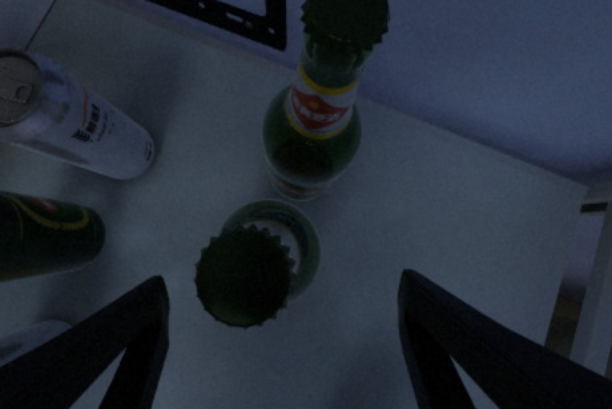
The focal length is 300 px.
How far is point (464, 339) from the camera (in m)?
0.062
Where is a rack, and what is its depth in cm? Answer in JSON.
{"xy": [604, 199], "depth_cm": 34.2}
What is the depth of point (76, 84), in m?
0.222
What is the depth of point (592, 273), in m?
0.325
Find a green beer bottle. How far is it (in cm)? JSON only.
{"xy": [41, 231], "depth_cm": 24.8}
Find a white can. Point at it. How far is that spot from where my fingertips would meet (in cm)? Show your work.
Where the fingertips would meet: at (280, 291), depth ≈ 9.7 cm
White can: at (84, 125), depth ≈ 23.0 cm
Forward = object depth − fingertip depth = 23.0 − 9.7 = 13.3 cm
Right of the fingertips ≈ -15.3 cm
Down from the fingertips ≈ -8.1 cm
Distance = √(forward² + right² + down²) = √(13.3² + (-15.3)² + (-8.1)²) = 21.8 cm
